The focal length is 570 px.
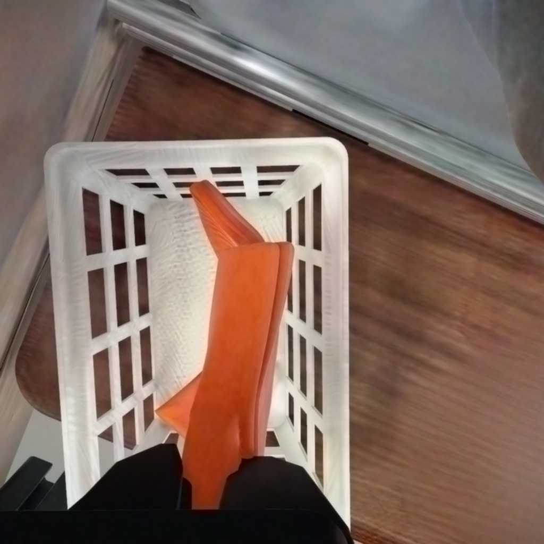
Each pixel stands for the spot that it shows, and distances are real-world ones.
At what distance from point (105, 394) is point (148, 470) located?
0.192m

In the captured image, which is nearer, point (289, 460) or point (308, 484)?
point (308, 484)

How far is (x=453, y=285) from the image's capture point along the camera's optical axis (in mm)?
257

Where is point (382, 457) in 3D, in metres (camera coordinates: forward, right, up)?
(0.268, 0.052, -0.087)

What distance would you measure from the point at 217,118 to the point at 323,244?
0.084 m

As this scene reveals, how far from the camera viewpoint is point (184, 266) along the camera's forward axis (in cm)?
25.4

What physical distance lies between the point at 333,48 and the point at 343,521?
134mm

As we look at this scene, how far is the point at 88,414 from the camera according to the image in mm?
207

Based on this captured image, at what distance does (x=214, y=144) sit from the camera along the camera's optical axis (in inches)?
7.27

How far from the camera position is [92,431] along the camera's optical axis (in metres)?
0.209

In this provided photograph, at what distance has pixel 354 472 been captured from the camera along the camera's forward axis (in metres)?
0.269

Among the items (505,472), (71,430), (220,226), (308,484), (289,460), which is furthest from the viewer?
(505,472)

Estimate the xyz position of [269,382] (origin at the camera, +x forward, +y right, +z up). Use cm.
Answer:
(17.9, -0.1, -3.5)

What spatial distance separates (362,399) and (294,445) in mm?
40

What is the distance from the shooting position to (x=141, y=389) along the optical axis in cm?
24.7

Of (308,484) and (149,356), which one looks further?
(149,356)

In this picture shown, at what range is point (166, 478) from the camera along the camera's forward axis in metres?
0.081
